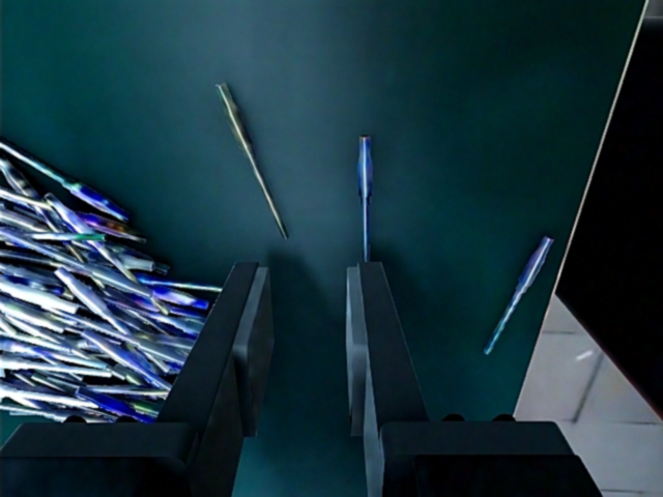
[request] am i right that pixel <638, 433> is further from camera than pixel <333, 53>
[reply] Yes.
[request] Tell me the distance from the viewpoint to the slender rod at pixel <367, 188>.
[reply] 13.4 cm.
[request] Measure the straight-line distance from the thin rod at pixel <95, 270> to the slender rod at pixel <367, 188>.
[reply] 8.8 cm.
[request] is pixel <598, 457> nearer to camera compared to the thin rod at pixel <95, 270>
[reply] No.
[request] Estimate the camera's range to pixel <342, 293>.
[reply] 15.6 cm.
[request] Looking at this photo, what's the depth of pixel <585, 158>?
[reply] 13.4 cm.
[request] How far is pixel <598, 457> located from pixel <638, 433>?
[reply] 13.7 cm.
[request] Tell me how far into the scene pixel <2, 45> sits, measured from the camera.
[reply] 12.0 cm.
